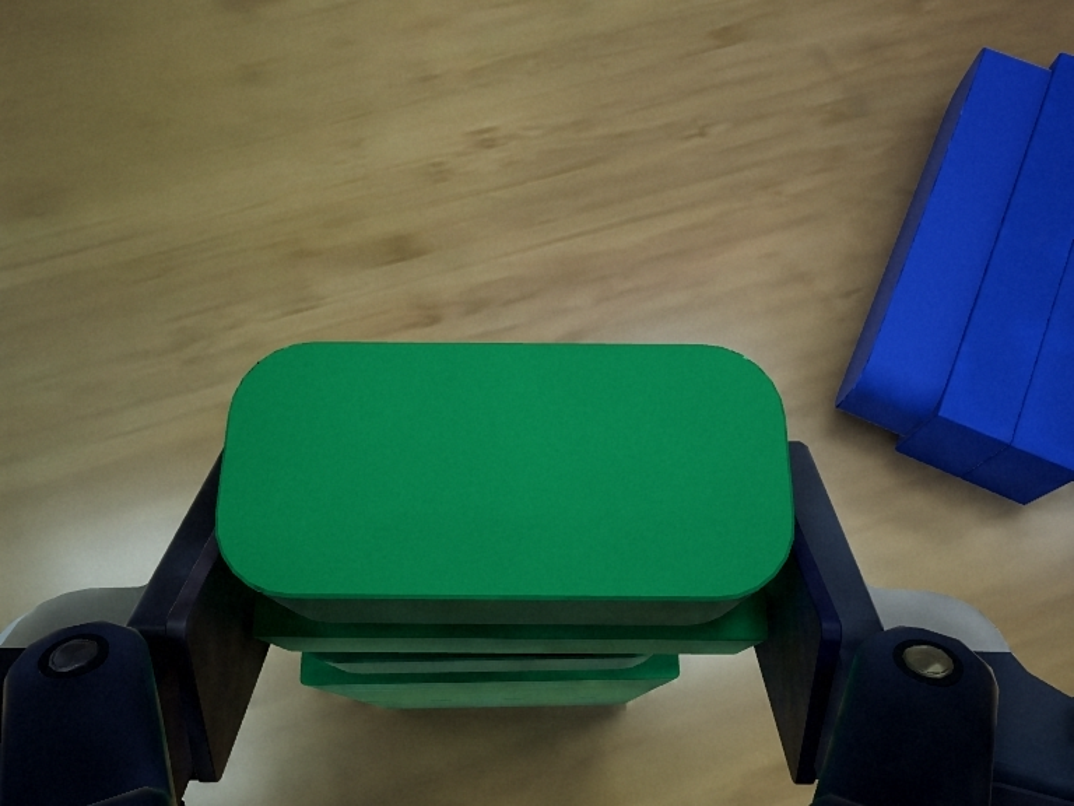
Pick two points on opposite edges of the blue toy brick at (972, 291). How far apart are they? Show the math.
True span: about 13.0 cm
Endpoints: (909, 457), (1063, 53)
Span in the image = sqrt((1063 - 909)^2 + (457 - 53)^2) = 432 px
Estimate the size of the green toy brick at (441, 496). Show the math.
True span: about 5.9 cm
Endpoints: (218, 495), (792, 499)
Span in the image = sqrt((792 - 218)^2 + (499 - 495)^2) = 574 px
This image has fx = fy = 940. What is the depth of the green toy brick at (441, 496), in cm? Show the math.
Distance from the camera = focal length * true span / span in the image = 940 * 5.9 / 574 = 9.7 cm
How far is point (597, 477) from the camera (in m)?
0.10
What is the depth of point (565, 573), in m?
0.09
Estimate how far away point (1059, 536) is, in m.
0.26
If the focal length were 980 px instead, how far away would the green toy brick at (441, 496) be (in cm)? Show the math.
Distance from the camera = focal length * true span / span in the image = 980 * 5.9 / 574 = 10.1 cm
